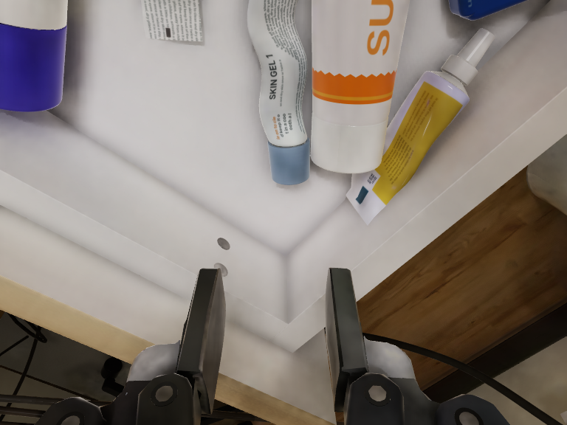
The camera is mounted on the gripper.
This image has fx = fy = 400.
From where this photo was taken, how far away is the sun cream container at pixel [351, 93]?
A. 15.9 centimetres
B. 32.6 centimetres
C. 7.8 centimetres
A.
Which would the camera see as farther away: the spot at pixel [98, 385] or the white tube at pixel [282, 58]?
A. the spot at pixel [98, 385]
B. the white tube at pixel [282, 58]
A.
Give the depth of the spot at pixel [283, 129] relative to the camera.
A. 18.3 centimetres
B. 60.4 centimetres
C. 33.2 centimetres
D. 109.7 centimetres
A.
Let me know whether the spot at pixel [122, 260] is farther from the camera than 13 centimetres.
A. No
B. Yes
B.
